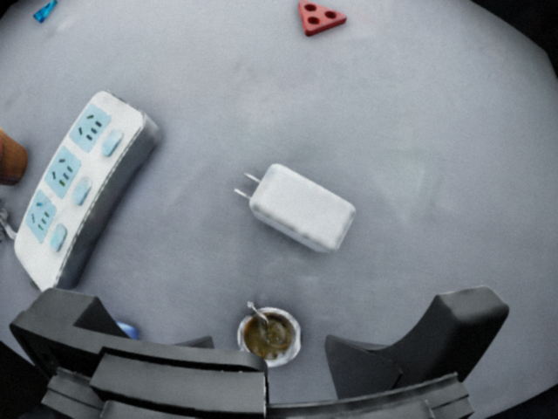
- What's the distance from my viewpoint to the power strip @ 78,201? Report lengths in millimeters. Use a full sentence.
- Relative to the camera, the power strip @ 78,201 sits at a depth of 151 millimetres.
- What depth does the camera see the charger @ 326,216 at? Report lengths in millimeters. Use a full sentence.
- Judging by eye, the charger @ 326,216 is 136 millimetres from the camera.
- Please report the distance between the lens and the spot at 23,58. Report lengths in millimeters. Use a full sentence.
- From the lens, the spot at 23,58 is about 212 millimetres away.
